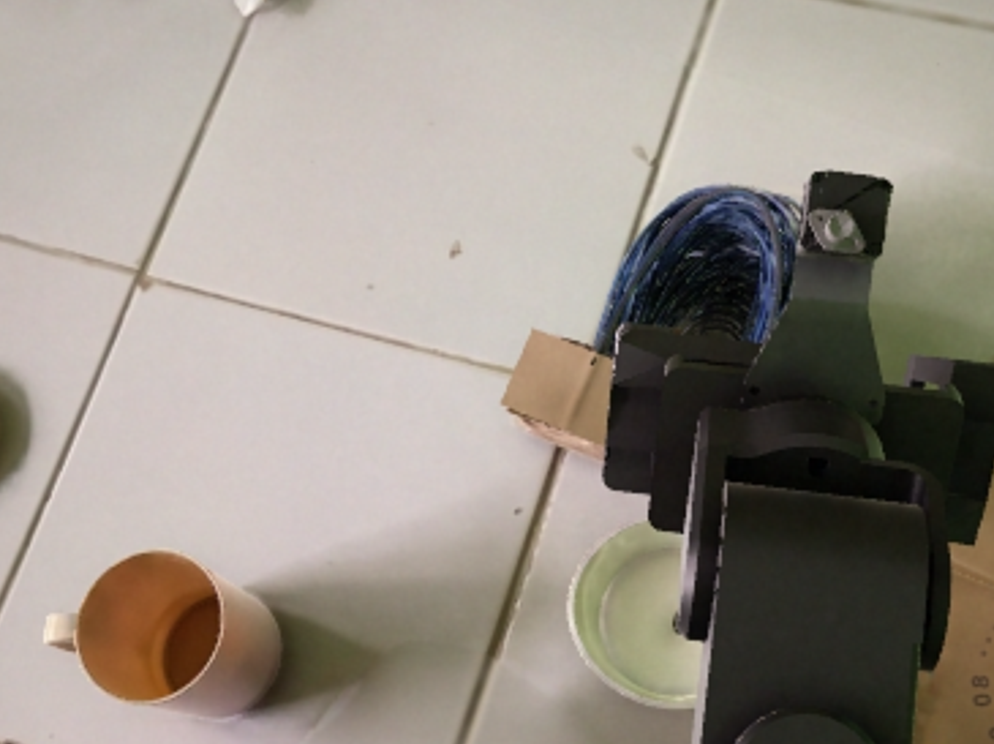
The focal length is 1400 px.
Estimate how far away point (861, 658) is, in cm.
38.4
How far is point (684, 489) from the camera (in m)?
0.499
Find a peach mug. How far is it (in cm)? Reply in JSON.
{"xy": [153, 639], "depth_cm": 81.9}
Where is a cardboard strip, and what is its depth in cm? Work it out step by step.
Pixel: (581, 410)
Edges: (551, 424), (582, 347)
Size in pixels = sqrt((582 - 551)^2 + (424 - 347)^2) = 83 px
Physical size ≈ 4.5 cm
Depth = focal length * physical size / size in pixels = 1400 * 4.5 / 83 = 75.9 cm
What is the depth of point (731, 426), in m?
0.449
